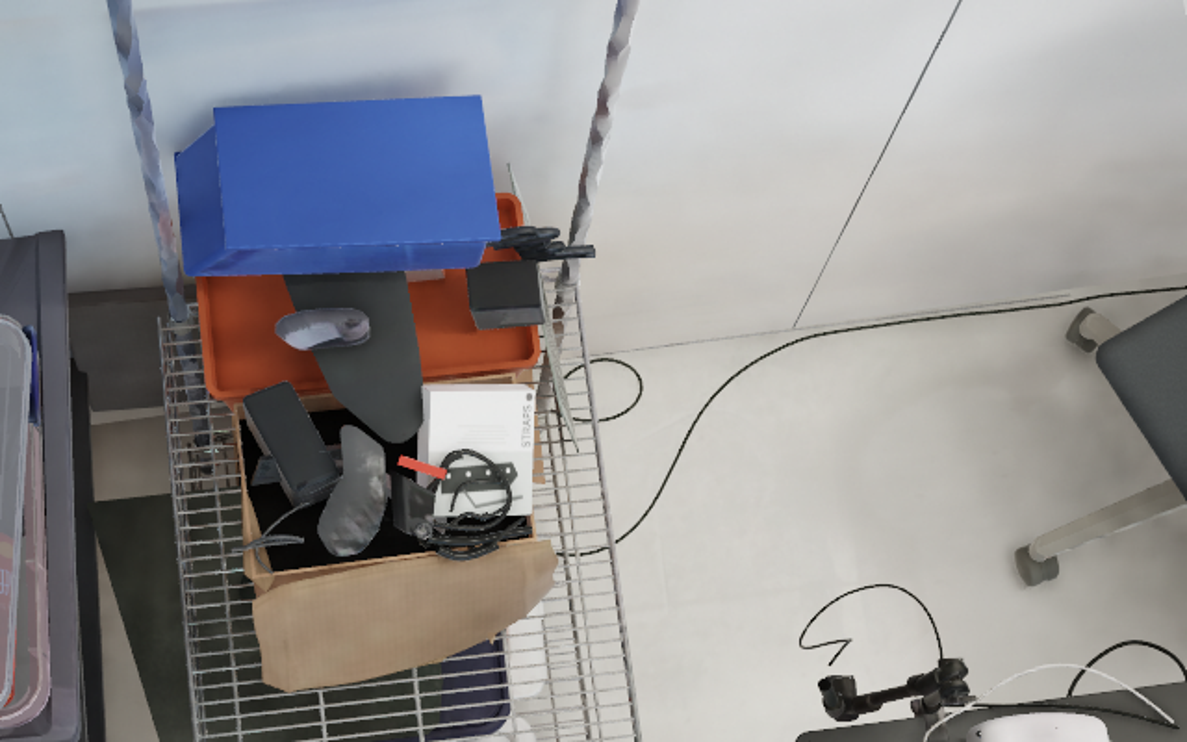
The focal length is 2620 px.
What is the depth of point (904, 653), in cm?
402.1
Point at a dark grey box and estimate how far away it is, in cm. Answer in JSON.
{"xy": [512, 286], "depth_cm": 307.0}
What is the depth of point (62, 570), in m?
3.071
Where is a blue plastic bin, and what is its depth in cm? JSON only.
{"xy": [334, 180], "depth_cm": 287.7}
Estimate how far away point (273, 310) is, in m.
3.159
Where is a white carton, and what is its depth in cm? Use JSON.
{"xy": [486, 427], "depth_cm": 303.4}
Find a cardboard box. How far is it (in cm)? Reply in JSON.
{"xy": [319, 605], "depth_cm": 305.5}
